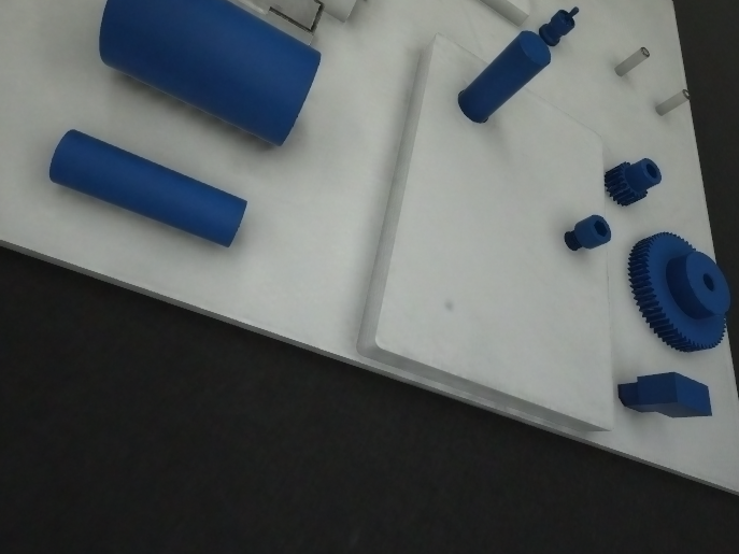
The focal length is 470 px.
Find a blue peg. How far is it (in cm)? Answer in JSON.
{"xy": [536, 56], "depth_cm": 17.2}
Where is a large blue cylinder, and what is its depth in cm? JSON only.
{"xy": [190, 30], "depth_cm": 13.1}
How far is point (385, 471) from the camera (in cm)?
15.2
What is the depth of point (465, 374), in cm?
15.5
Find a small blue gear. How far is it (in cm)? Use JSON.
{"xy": [625, 175], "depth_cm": 24.8}
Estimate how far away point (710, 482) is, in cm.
21.2
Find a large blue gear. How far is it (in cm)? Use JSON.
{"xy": [696, 310], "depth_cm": 22.6}
